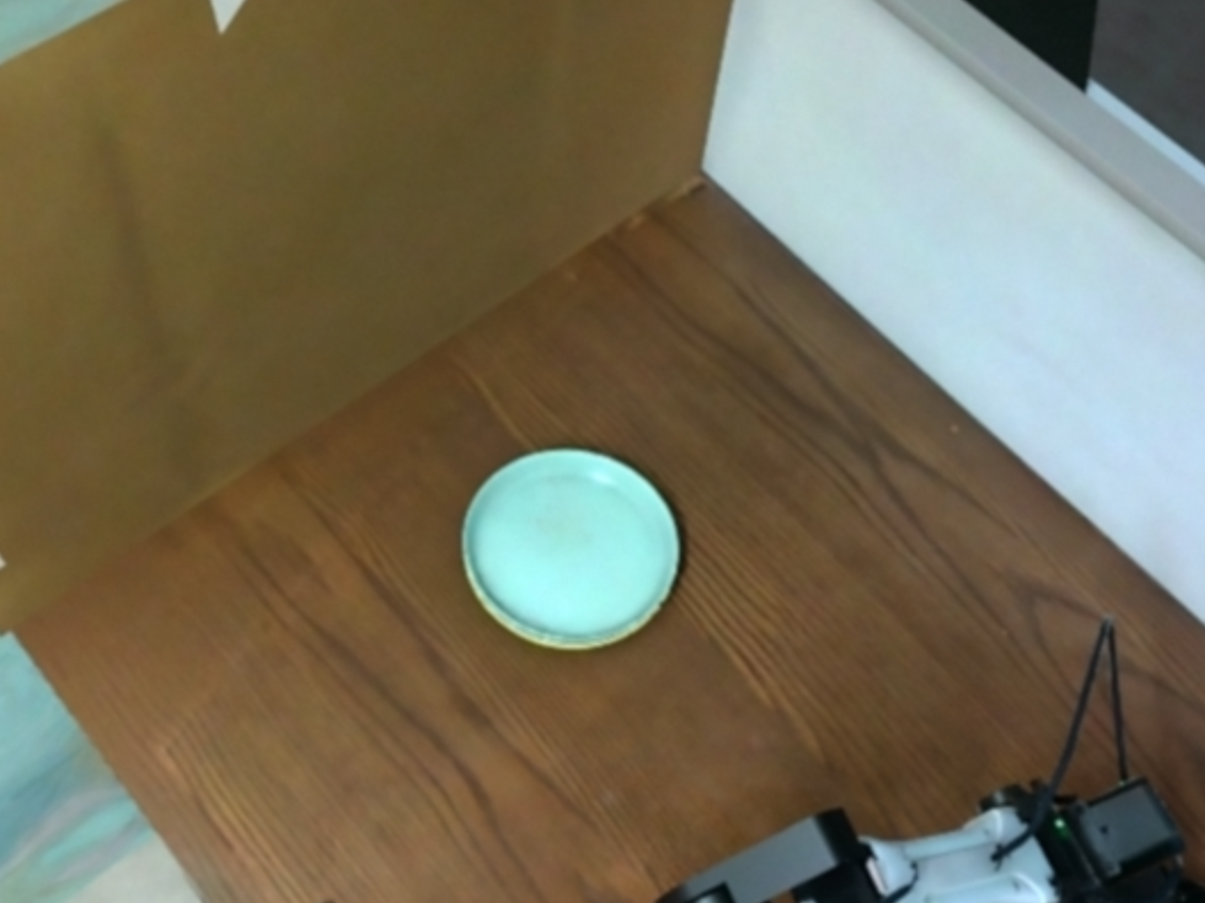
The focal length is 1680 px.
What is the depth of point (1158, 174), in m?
1.25
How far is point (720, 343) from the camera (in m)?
1.60
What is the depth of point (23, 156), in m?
1.03
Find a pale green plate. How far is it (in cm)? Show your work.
Pixel: (587, 557)
Opposite edges: (463, 546), (677, 546)
Size in the image = 677 - 463 = 214 px
Physical size ~ 18.5 cm
Depth = focal length * physical size / size in the image = 1680 * 18.5 / 214 = 145.2 cm
